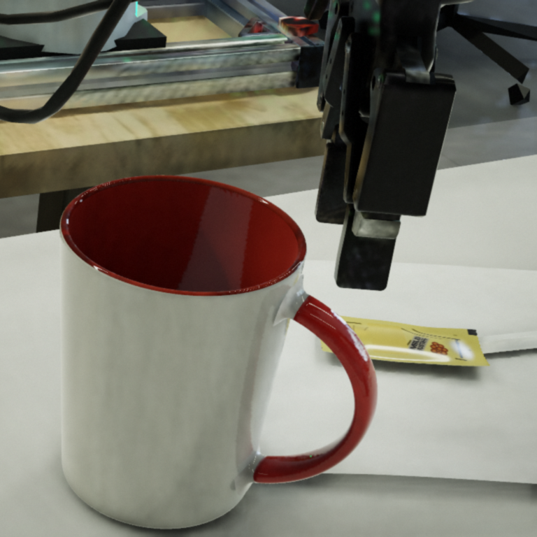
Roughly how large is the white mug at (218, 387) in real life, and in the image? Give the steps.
Actual span ≈ 12.8 cm
Edges: (217, 181), (220, 515)
Apparent span = √((220 - 217)² + (515 - 181)²) = 334 px
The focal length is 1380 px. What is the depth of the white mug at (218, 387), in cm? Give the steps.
Distance = focal length × actual span / apparent span = 1380 × 12.8 / 334 = 52.9 cm
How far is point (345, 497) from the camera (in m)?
0.555
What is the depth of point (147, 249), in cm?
54.7
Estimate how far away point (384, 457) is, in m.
0.573
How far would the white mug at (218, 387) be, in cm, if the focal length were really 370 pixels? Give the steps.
Distance = focal length × actual span / apparent span = 370 × 12.8 / 334 = 14.2 cm
